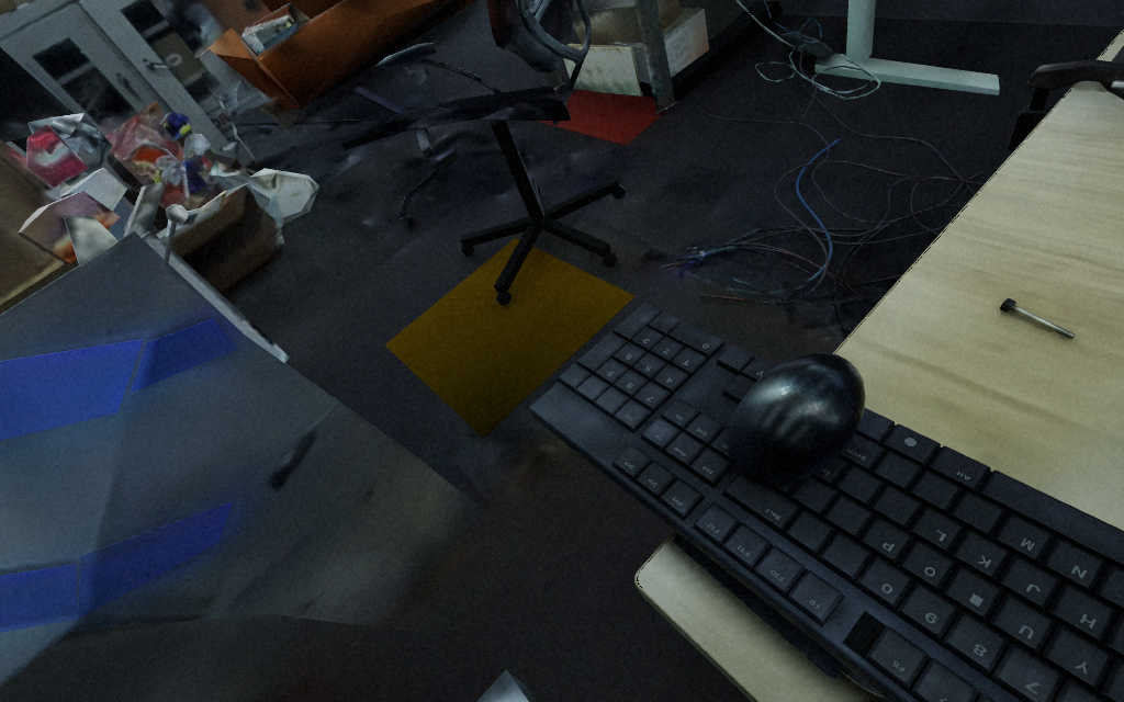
At full length, the black mouse measures close to 3.5 inches.
By my estimate, the black mouse is 11.9 inches from the camera.
